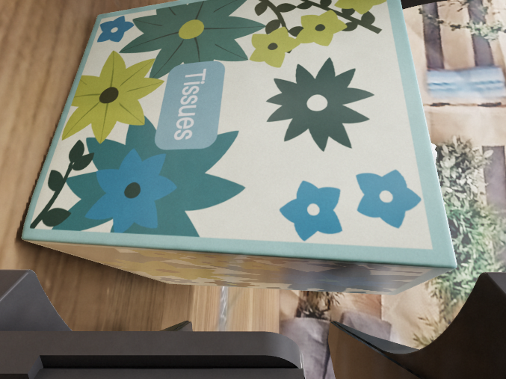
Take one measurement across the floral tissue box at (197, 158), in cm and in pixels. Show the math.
Physical size ~ 12.9 cm
Edge pixels: (38, 179), (428, 128)
Size in pixels = sqrt((428 - 38)**2 + (179 - 128)**2) = 393 px
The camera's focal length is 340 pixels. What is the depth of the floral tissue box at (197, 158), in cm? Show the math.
Depth = focal length * physical size / size in pixels = 340 * 12.9 / 393 = 11.2 cm
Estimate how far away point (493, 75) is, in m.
0.575
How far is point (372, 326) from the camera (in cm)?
47.3
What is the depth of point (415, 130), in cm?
9.8
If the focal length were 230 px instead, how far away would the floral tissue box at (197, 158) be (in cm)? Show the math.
Depth = focal length * physical size / size in pixels = 230 * 12.9 / 393 = 7.5 cm
